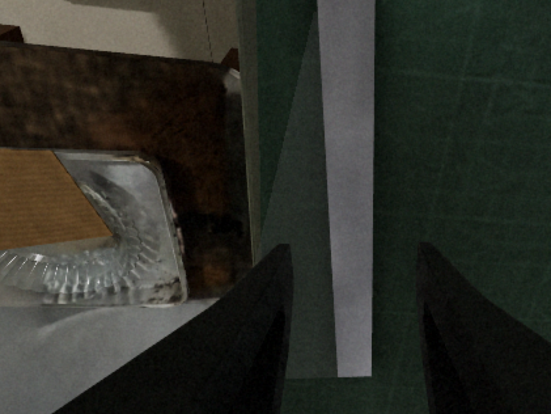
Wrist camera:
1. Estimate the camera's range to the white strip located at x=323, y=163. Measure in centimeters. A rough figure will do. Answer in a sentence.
The range from the camera to the white strip located at x=323, y=163 is 14 centimetres.
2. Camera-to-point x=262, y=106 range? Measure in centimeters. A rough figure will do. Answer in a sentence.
The estimated depth of point x=262, y=106 from the camera is 14 centimetres.
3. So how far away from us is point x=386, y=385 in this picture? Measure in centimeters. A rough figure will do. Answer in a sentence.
The distance between the lens and point x=386, y=385 is 21 centimetres.
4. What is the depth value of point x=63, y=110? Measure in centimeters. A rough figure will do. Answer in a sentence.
From the lens, point x=63, y=110 is about 75 centimetres away.
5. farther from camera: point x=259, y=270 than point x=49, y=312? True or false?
false
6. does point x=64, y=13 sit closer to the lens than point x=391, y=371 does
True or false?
false
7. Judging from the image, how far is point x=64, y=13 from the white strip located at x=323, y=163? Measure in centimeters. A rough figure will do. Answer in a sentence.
Point x=64, y=13 and the white strip located at x=323, y=163 are 94 centimetres apart.
